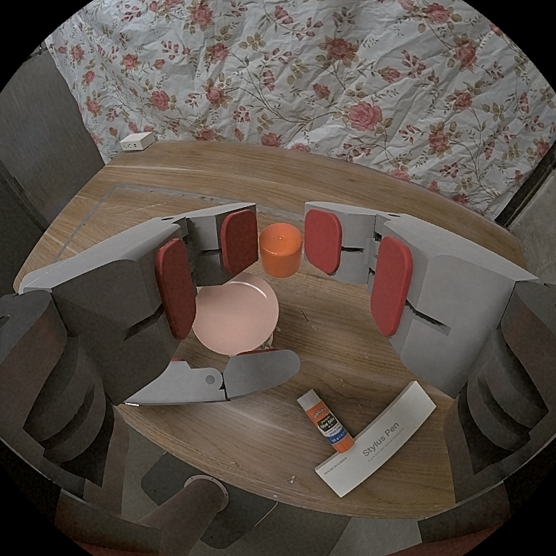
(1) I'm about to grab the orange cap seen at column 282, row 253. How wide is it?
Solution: 2.5 cm
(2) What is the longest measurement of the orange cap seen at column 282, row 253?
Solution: 3.5 cm
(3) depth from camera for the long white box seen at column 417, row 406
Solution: 25.2 cm
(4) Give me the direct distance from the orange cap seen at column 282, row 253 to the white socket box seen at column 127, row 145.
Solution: 92.7 cm
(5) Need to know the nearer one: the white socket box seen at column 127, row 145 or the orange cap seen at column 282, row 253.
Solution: the orange cap
